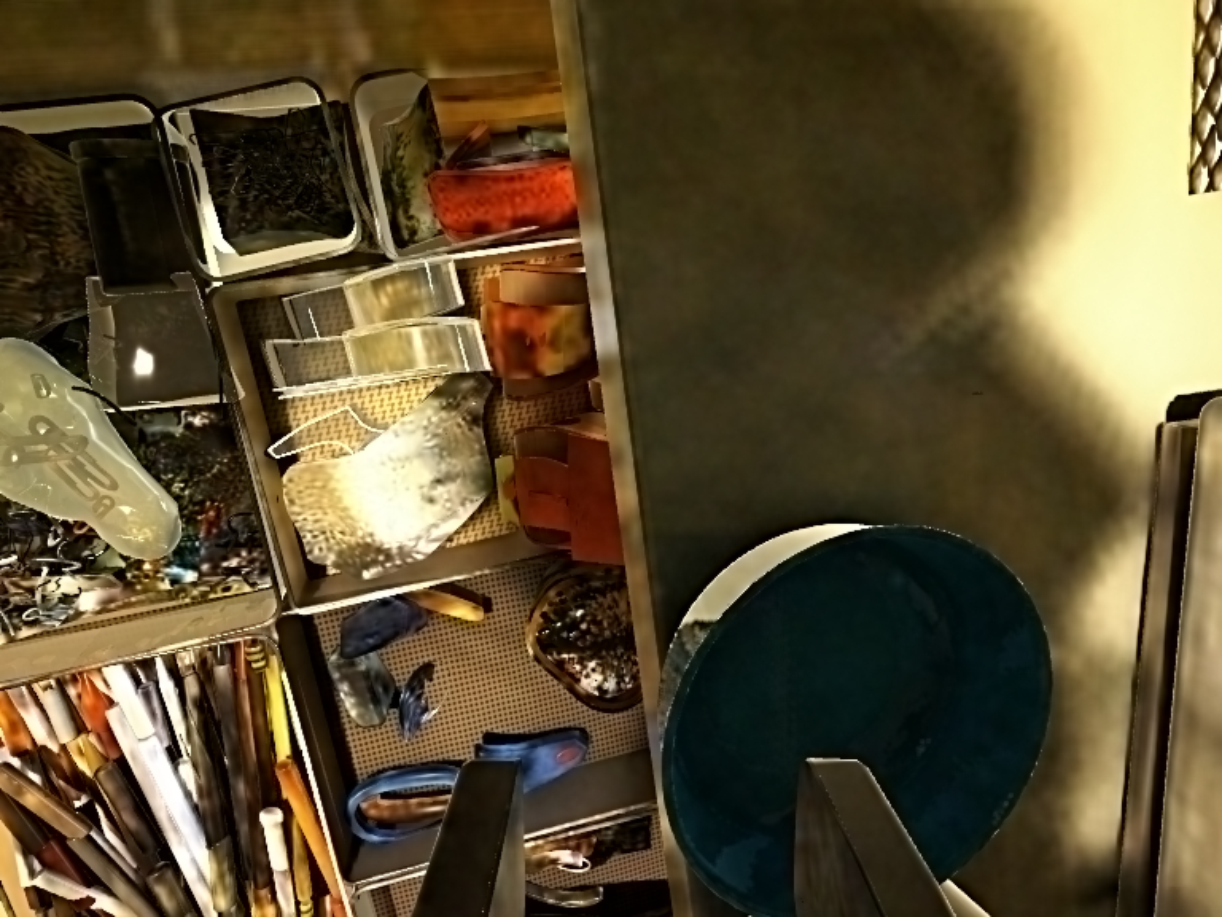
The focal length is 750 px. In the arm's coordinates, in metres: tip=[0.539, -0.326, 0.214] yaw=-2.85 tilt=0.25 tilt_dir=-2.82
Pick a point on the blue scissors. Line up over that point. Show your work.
Blue scissors: pixel (366, 795)
Going straight down, the gripper lands at: (476, 426)
Gap right in the image ≈ -0.066 m
Gap up in the image ≈ -0.202 m
Image right, in the arm's axes = (cos(yaw), sin(yaw)) = (cos(-2.85), sin(-2.85)) = (-0.958, -0.287)
Image up, in the arm's axes = (-sin(yaw), cos(yaw)) = (0.287, -0.958)
Move = gap right × image right + gap up × image up = -0.066 × (-0.958, -0.287) + (-0.202) × (0.287, -0.958) = (0.005, 0.212) m
Goal = tip + move = (0.539, -0.326) + (0.005, 0.212) = (0.544, -0.114) m
Length of the move = √(0.005² + 0.212²) = 0.212 m
Lined up before moving (within 0.02 m)? 0.212 ≥ 0.02, so no
